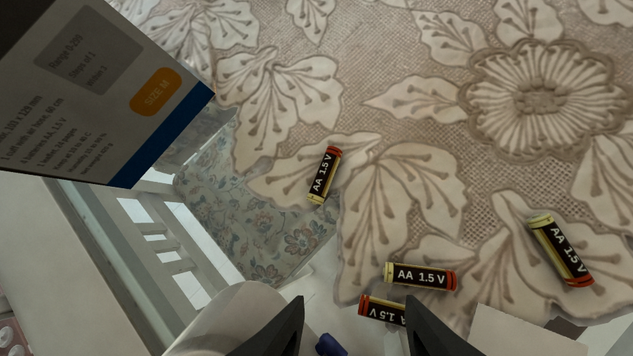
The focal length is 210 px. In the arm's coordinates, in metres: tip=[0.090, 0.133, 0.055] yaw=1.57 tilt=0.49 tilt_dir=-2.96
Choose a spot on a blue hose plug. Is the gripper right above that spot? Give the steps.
Blue hose plug: pixel (332, 353)
Where the gripper would land: (361, 279)
Offset right in the picture ≈ -0.018 m
Offset up in the picture ≈ -0.045 m
Picture right, in the arm's axes = (cos(yaw), sin(yaw)) = (cos(1.57), sin(1.57)) = (0.001, 1.000)
Picture up, in the arm's axes = (-sin(yaw), cos(yaw)) = (-1.000, 0.001)
Move = offset right × picture right + offset up × picture up = -0.018 × (0.001, 1.000) + (-0.045) × (-1.000, 0.001) = (0.045, -0.018) m
Goal = tip + move = (0.090, 0.133) + (0.045, -0.018) = (0.135, 0.115) m
Length of the move = √(0.045² + (-0.018)²) = 0.048 m
Lined up (within 0.02 m)? 0.048 ≥ 0.02, so no
